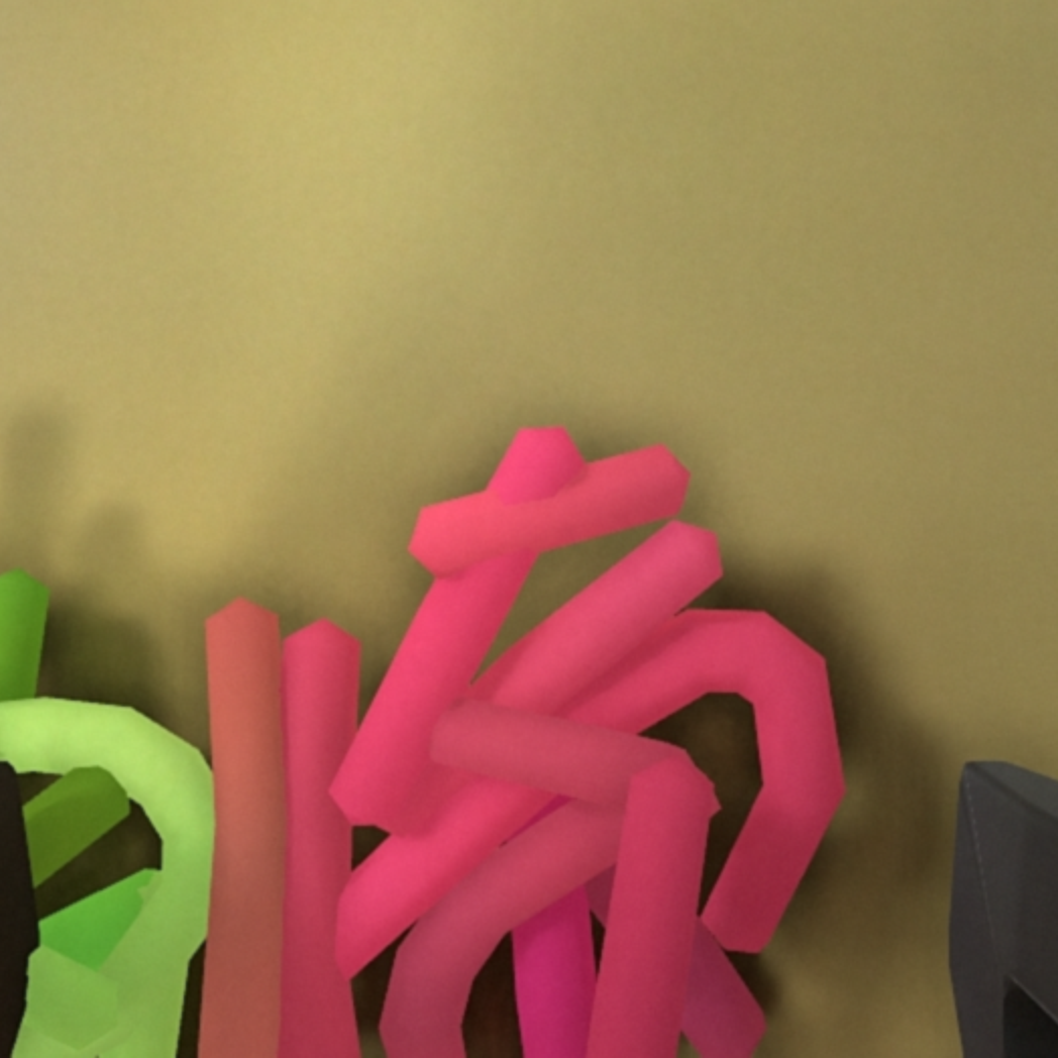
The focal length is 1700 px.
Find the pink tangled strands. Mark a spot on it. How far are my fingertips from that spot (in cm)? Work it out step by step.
Where the fingertips would meet: pixel (492, 856), depth: about 10.5 cm
Pink tangled strands: pixel (287, 786), depth: about 10.8 cm
Forward = object depth - fingertip depth = 10.8 - 10.5 = 0.3 cm
Right of the fingertips: about -1.3 cm
Down from the fingertips: about -0.4 cm
Straight-line distance = sqrt(forward^2 + right^2 + down^2) = sqrt(0.3^2 + (-1.3)^2 + (-0.4)^2) = 1.4 cm
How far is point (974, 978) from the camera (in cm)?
9.8
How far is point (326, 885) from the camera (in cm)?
10.8
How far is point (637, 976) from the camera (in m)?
0.098
